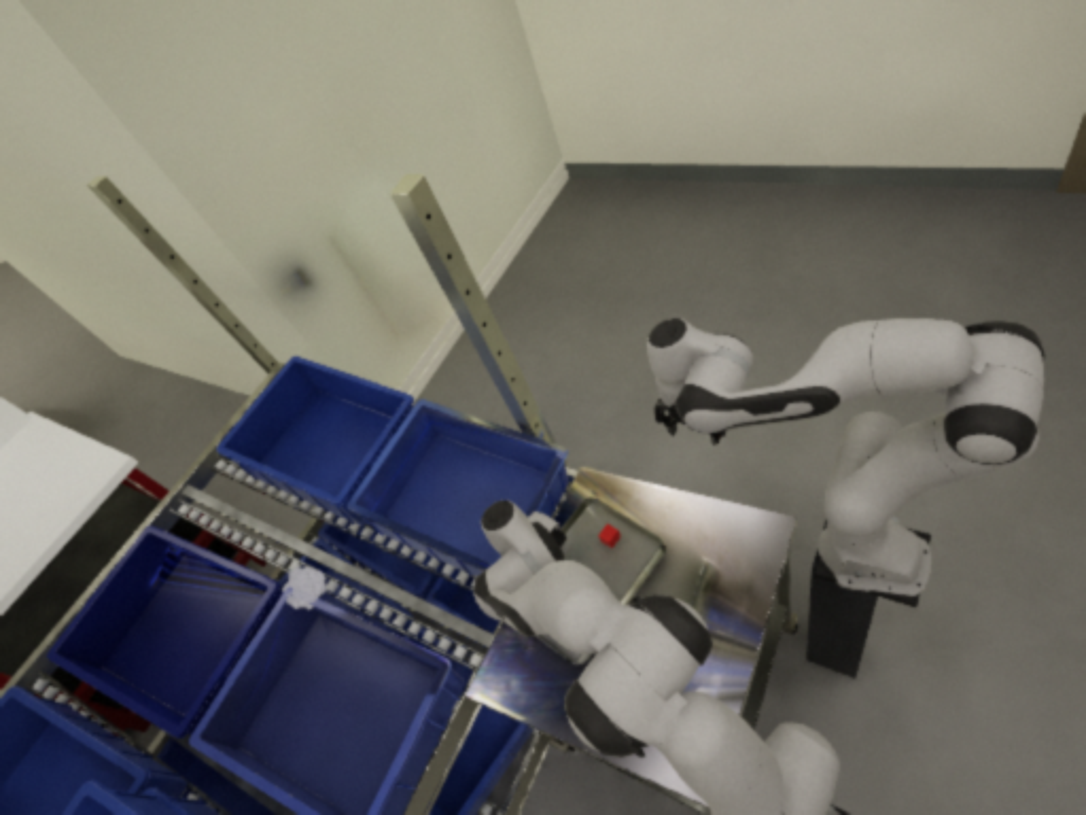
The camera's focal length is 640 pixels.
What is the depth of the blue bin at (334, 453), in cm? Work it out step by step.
Actual size ≈ 38.6 cm
Opposite edges: (287, 492), (338, 369)
Apparent size = √((338 - 287)² + (492 - 369)²) = 133 px
Distance = focal length · actual size / apparent size = 640 · 38.6 / 133 = 185.7 cm
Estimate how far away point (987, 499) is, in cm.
209.3
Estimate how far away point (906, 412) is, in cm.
236.4
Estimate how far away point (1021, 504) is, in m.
2.054
